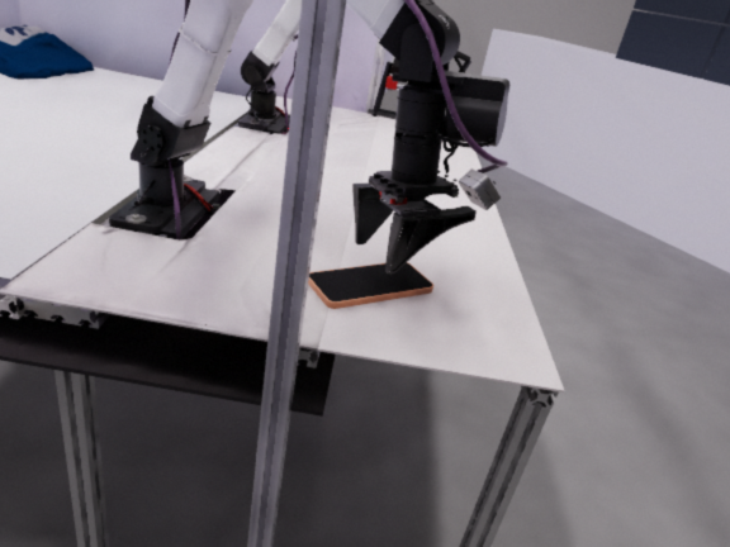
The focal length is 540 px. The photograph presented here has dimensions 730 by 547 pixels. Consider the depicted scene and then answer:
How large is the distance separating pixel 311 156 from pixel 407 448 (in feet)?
4.000

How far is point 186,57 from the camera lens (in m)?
0.690

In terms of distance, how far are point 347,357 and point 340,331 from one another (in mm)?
1232

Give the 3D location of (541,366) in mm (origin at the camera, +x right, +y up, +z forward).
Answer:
(203, -107, 614)

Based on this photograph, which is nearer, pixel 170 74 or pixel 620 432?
pixel 170 74

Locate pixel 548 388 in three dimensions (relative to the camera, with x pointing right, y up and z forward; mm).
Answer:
(199, -124, 580)

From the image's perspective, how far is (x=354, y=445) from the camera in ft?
4.882

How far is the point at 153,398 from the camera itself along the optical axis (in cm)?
152.1

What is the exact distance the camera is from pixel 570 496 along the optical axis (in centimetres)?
144.9

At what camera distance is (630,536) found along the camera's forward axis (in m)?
1.367

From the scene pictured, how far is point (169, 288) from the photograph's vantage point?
0.635m

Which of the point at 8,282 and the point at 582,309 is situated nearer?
the point at 8,282

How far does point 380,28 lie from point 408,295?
0.320 meters

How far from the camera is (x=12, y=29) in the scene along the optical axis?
4.855 ft

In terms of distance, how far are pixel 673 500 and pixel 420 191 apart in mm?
1392

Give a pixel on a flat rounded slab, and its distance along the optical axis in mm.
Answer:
[323,284], 680 mm

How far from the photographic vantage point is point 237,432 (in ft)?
4.794

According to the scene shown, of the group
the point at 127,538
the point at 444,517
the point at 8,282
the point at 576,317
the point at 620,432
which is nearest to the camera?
the point at 8,282
